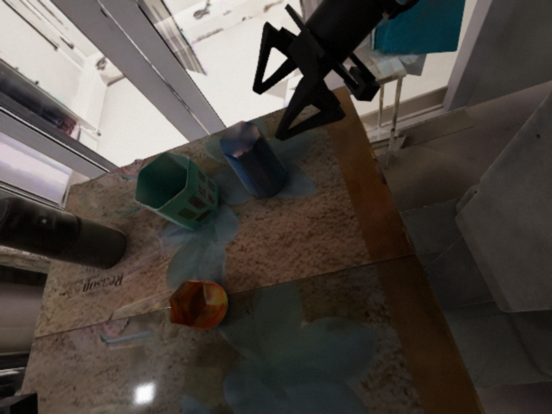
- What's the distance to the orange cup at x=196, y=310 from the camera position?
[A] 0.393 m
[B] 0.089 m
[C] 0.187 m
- A
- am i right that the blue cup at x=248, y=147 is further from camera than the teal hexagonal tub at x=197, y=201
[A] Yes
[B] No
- B
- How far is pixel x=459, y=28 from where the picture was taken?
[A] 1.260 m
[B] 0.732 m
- B
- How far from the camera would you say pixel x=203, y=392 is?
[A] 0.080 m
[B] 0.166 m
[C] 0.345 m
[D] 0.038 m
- C
